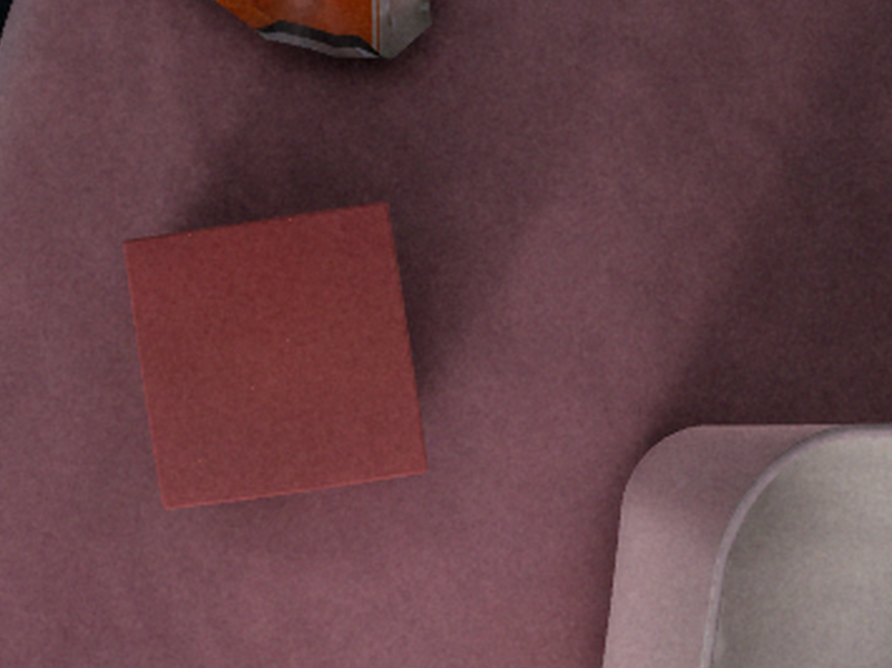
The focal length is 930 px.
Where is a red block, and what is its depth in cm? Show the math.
Location: (270, 330)
Opposite edges: (255, 221), (296, 491)
Apparent span = √((296 − 255)² + (491 − 221)²) = 273 px
Actual span ≈ 7.3 cm
Depth = focal length × actual span ÷ apparent span = 930 × 7.3 ÷ 273 = 24.9 cm
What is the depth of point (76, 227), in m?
0.31
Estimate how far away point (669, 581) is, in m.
0.23
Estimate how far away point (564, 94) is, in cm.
31.8
